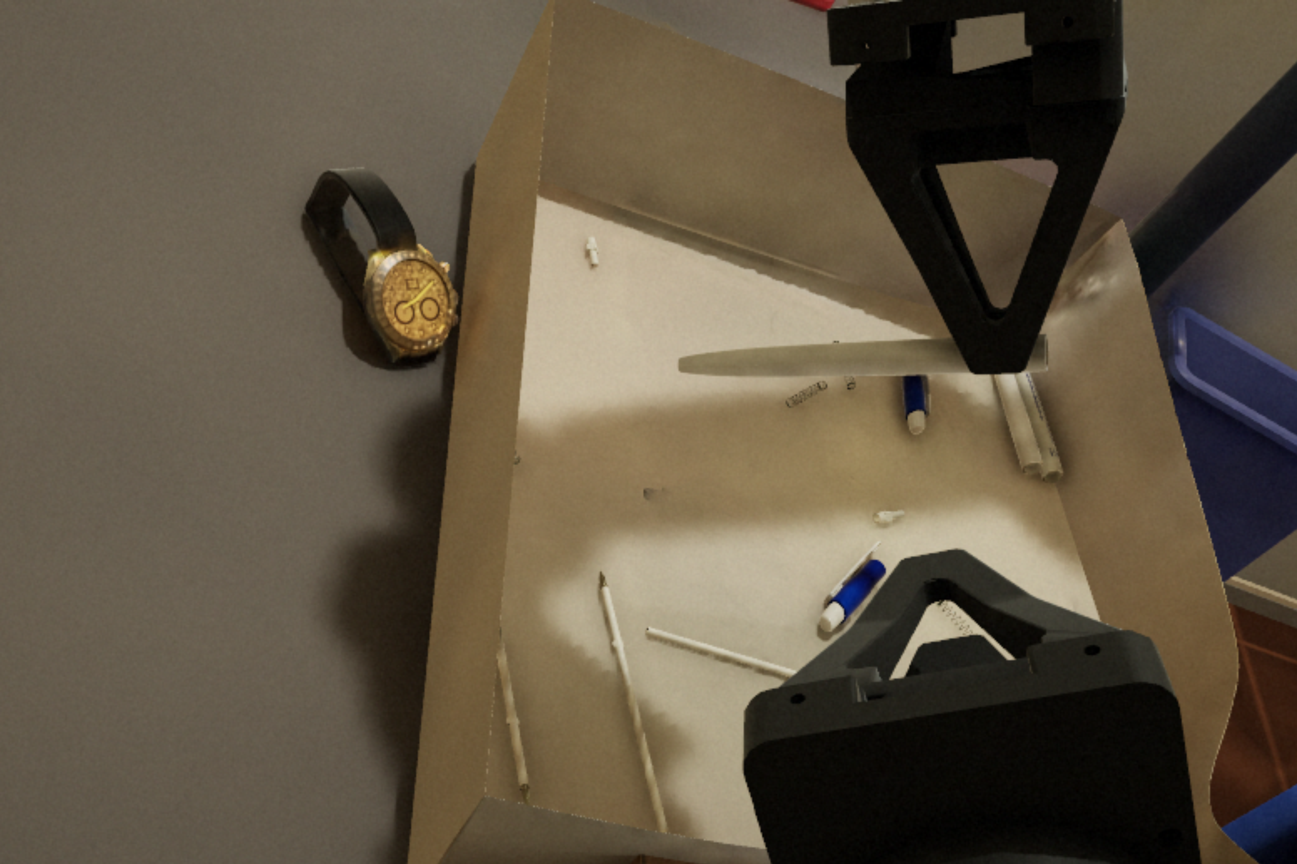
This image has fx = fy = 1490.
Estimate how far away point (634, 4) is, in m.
0.864
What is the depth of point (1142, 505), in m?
0.677
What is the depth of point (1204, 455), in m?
1.613
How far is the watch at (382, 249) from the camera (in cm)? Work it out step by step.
Real size ~ 8.7 cm
Edge pixels: (337, 169), (441, 353)
Apparent size = sqrt((441 - 337)**2 + (353 - 169)**2) = 211 px
Depth = focal length * real size / apparent size = 1490 * 8.7 / 211 = 61.4 cm
